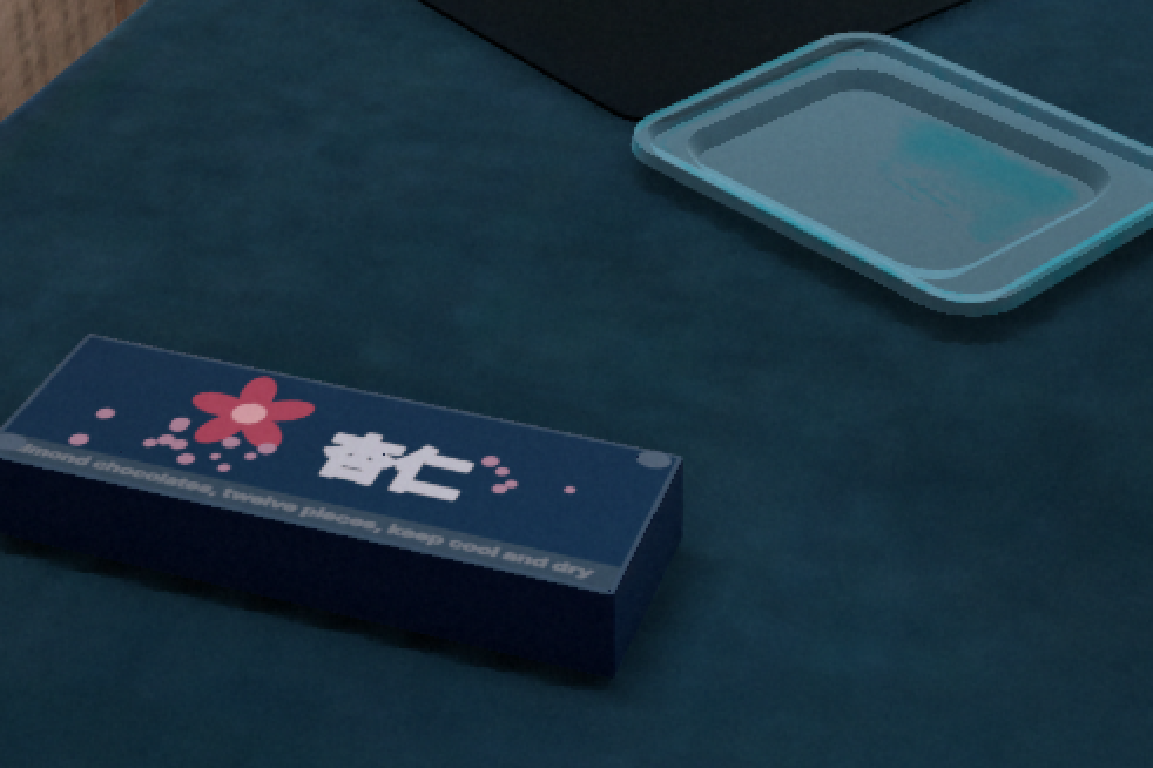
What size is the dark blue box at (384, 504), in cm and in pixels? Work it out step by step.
True size ≈ 16.5 cm
Edge pixels: (11, 417), (664, 571)
Size in the image = sqrt((664 - 11)^2 + (571 - 417)^2) = 671 px
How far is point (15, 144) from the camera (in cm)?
70.5
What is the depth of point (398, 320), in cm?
60.7
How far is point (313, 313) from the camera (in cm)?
61.1
